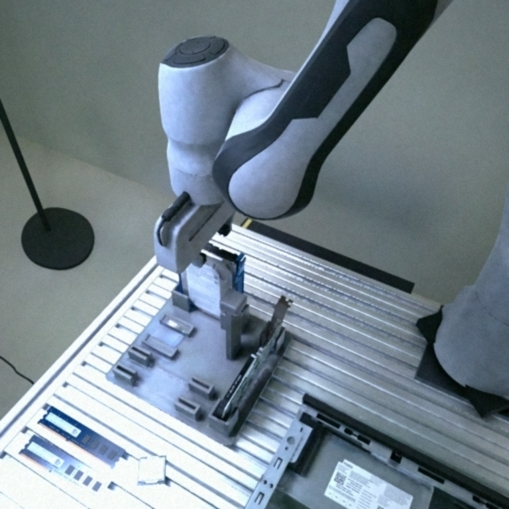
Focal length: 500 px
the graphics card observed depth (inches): 28.1
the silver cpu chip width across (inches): 1.4
